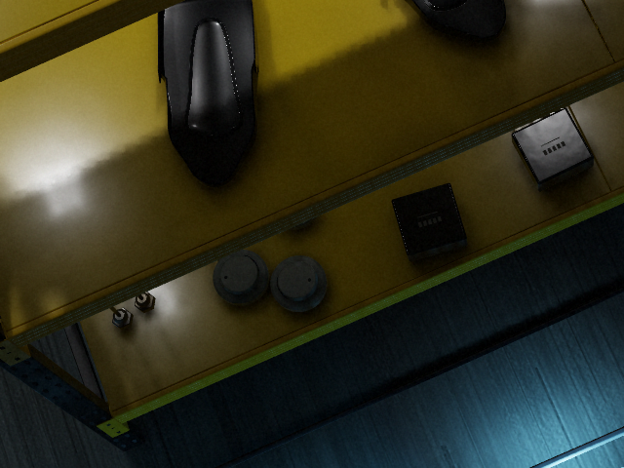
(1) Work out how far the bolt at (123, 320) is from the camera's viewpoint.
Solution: 2.82 m
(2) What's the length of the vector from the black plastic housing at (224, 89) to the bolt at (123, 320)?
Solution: 0.62 m
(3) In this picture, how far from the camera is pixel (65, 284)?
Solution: 2.31 m
